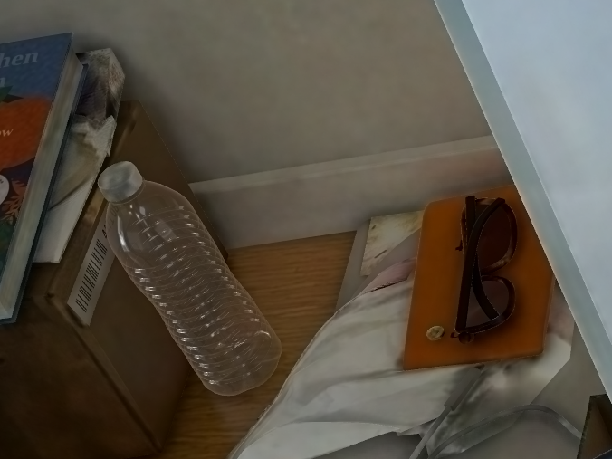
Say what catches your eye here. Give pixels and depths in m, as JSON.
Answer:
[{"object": "clear plastic water bottle", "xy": [215, 324], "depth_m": 1.740}, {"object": "glasses", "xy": [495, 235], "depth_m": 1.746}]

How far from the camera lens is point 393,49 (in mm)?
1767

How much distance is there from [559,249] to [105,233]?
3.058 feet

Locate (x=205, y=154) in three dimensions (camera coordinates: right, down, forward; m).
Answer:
(-0.073, -0.055, 1.874)

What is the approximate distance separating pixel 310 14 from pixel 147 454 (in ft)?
1.058

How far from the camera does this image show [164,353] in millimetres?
1794

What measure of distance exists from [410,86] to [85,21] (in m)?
0.232

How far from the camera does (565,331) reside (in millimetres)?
1682

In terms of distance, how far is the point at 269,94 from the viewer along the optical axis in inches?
71.67

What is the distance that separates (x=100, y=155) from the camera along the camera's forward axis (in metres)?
1.737

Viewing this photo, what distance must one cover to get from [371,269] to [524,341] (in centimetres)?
17.5

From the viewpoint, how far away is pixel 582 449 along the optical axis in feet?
4.766

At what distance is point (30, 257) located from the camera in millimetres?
1683

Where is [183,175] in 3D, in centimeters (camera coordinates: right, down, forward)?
(-9.0, -4.0, 189.4)

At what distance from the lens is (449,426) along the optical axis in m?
1.650
